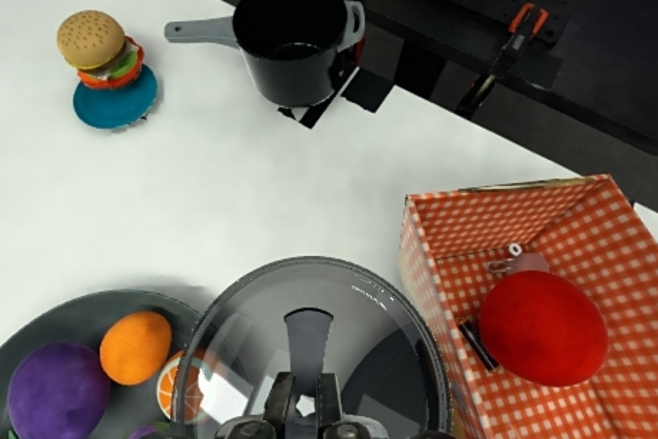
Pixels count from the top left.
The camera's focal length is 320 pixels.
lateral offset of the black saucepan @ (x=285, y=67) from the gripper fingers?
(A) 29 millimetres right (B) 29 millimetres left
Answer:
B
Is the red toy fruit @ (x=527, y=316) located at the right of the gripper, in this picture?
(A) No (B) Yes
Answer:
B
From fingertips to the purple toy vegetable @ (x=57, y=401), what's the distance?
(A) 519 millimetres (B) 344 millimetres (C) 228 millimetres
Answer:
C
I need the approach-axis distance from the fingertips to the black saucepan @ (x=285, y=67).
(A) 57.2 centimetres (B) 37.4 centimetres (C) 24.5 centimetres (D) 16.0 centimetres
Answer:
D
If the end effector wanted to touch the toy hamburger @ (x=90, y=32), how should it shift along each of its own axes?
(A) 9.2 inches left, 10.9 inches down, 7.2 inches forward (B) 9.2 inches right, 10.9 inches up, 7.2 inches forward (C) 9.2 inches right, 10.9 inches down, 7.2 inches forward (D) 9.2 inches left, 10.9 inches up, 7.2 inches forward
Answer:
D
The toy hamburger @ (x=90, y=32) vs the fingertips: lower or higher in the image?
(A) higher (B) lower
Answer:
A
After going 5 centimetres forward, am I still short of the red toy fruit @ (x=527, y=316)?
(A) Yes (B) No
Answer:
A
